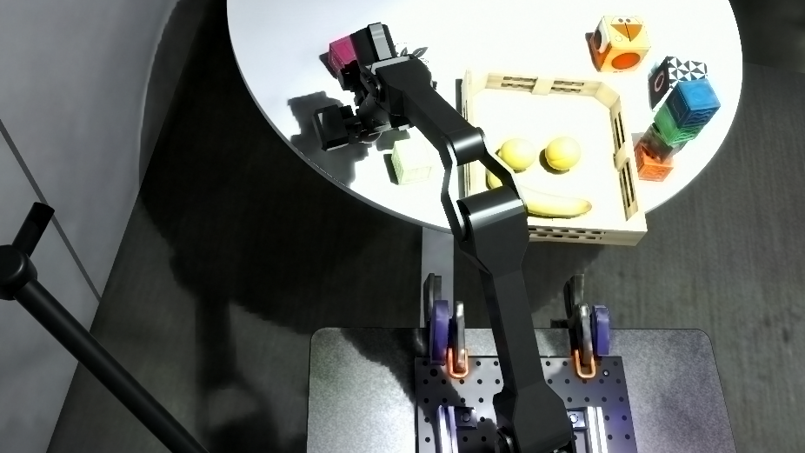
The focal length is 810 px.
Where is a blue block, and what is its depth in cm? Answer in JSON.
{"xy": [684, 111], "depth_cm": 122.2}
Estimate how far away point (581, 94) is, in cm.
145.0
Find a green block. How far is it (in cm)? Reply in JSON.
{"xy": [686, 135], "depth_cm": 128.5}
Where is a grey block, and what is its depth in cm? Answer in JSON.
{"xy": [650, 141], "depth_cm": 133.3}
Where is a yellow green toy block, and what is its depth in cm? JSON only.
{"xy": [418, 163], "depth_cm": 126.6}
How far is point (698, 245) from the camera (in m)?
2.161
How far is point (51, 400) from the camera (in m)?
1.632
